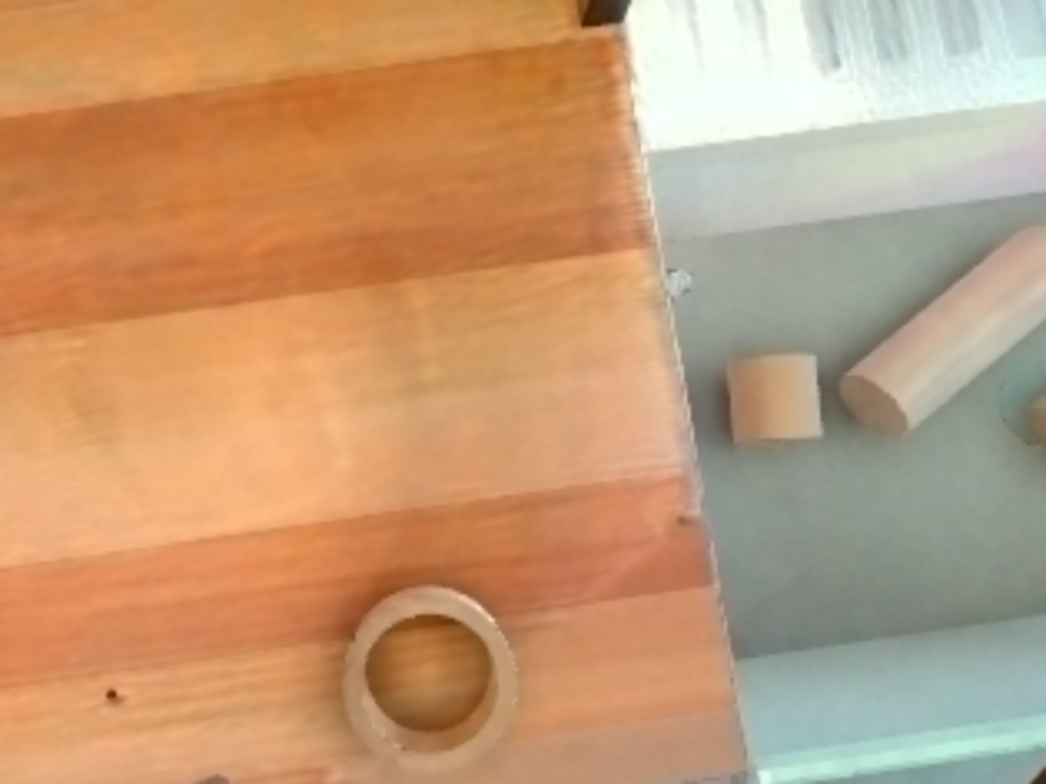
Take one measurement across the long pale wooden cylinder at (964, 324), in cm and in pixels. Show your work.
Real size ≈ 2.9 cm
Endpoints: (940, 295), (995, 362)
Size in the image = √((995 − 940)² + (362 − 295)²) = 87 px
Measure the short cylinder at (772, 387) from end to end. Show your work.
Real size ≈ 3.0 cm
Endpoints: (770, 356), (777, 441)
Size in the image = √((777 − 770)² + (441 − 356)²) = 85 px
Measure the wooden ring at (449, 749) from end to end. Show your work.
Real size ≈ 4.2 cm
Endpoints: (428, 588), (428, 773)
Size in the image = 773 − 588 = 185 px
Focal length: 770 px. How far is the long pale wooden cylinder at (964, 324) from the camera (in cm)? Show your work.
Depth = focal length × real size ÷ size in the image = 770 × 2.9 ÷ 87 = 25.7 cm
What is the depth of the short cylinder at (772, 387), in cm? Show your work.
Depth = focal length × real size ÷ size in the image = 770 × 3.0 ÷ 85 = 27.2 cm
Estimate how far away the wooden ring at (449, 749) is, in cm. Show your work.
Depth = focal length × real size ÷ size in the image = 770 × 4.2 ÷ 185 = 17.5 cm
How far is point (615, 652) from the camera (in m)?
0.197
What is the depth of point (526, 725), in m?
0.196
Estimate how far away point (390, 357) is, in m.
0.203
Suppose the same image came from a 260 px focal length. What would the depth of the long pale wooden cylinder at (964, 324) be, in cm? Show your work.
Depth = focal length × real size ÷ size in the image = 260 × 2.9 ÷ 87 = 8.7 cm
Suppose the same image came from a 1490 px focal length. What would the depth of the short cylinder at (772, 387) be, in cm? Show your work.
Depth = focal length × real size ÷ size in the image = 1490 × 3.0 ÷ 85 = 52.6 cm
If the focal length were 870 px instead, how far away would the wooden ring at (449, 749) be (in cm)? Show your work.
Depth = focal length × real size ÷ size in the image = 870 × 4.2 ÷ 185 = 19.8 cm
